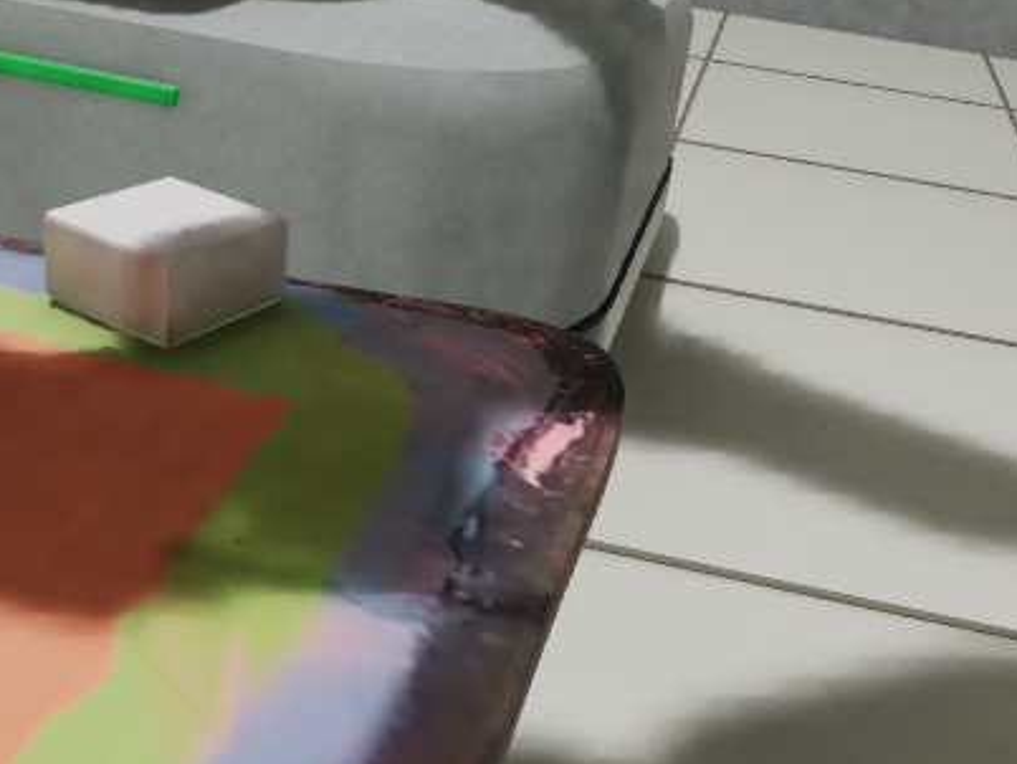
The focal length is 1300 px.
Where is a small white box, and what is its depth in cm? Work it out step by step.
Pixel: (223, 261)
Opposite edges: (44, 217), (275, 300)
Apparent span = √((275 − 44)² + (300 − 217)²) = 245 px
Actual span ≈ 6.4 cm
Distance = focal length × actual span / apparent span = 1300 × 6.4 / 245 = 34.0 cm
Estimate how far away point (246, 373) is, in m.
0.331
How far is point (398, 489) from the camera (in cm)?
29.1
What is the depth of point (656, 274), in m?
1.100
